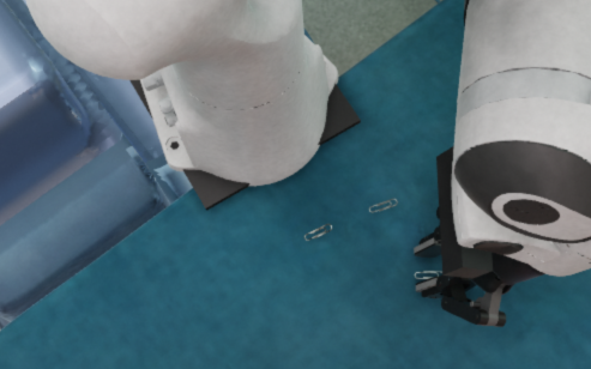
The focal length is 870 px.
The camera sees the surface at (x=287, y=350) at a depth of 77.6cm.
The camera sees the surface at (x=261, y=250) at a depth of 80.7cm.
The camera sees the surface at (x=121, y=247) at a depth of 81.5cm.
The camera sees the surface at (x=522, y=107) at a depth of 48.3cm.
